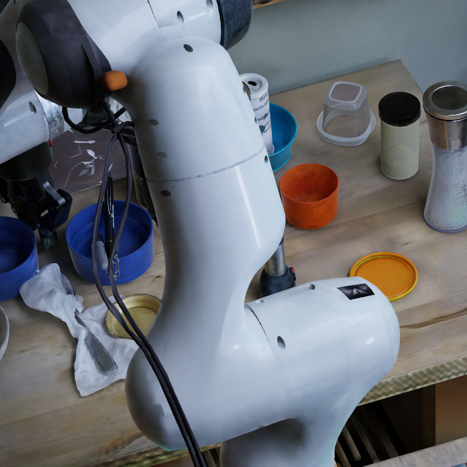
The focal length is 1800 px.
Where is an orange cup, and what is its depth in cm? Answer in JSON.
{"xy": [307, 205], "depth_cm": 217.2}
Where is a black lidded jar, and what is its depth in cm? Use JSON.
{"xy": [394, 147], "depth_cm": 222.0}
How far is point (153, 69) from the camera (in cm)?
151.4
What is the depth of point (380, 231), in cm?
219.4
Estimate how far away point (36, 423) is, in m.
2.03
